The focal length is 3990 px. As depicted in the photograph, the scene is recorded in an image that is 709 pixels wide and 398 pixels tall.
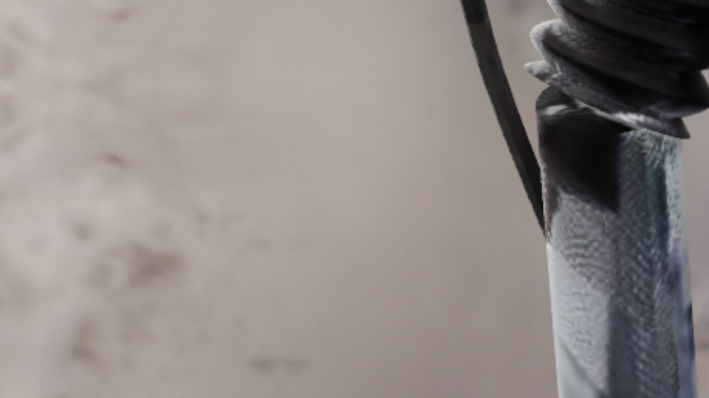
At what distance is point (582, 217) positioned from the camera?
1152mm

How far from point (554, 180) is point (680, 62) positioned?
0.175 ft

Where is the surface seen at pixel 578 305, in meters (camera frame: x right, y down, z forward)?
(0.065, 0.031, 1.168)

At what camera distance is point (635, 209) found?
1.149 metres

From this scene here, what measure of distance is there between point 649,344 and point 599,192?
5.3 centimetres

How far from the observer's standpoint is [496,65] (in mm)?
1123

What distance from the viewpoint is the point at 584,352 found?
1.175 meters

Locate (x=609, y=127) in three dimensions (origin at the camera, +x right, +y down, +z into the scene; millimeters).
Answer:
(73, -20, 1140)

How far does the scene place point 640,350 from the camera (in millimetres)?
1170

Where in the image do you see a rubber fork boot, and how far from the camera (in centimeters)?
(632, 8), 112.8 centimeters

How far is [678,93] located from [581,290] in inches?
2.77

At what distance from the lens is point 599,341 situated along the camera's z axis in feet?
3.839

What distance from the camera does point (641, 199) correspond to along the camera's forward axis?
1.148m

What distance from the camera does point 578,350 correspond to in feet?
3.859
